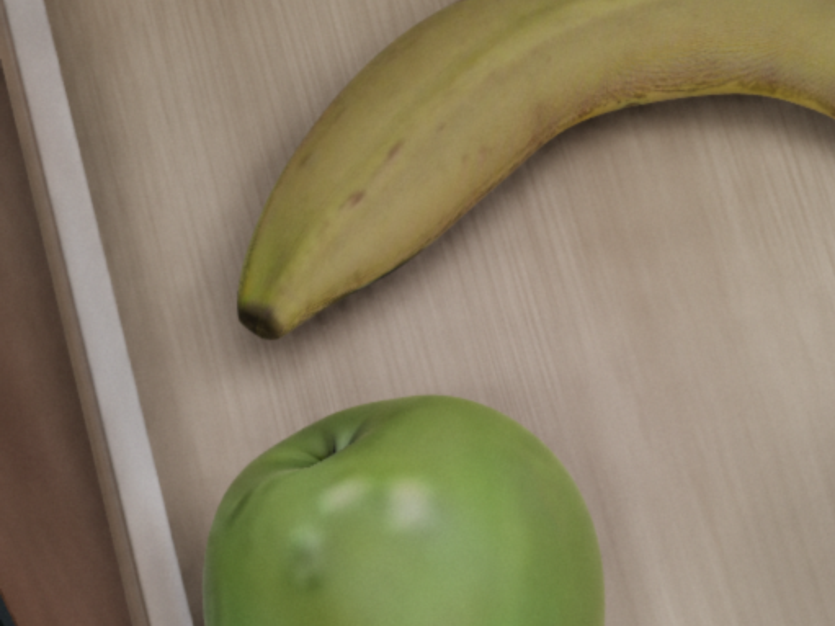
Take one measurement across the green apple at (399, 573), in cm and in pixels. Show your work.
Real size: about 7.8 cm
Endpoints: (202, 573), (604, 573)
Apparent size = 604 - 202 = 402 px
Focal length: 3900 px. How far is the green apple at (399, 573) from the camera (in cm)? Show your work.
Depth = focal length * real size / apparent size = 3900 * 7.8 / 402 = 75.7 cm
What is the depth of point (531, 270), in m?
0.850
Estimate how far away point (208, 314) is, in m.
0.837
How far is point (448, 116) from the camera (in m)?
0.825
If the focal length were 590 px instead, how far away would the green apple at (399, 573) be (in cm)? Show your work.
Depth = focal length * real size / apparent size = 590 * 7.8 / 402 = 11.4 cm
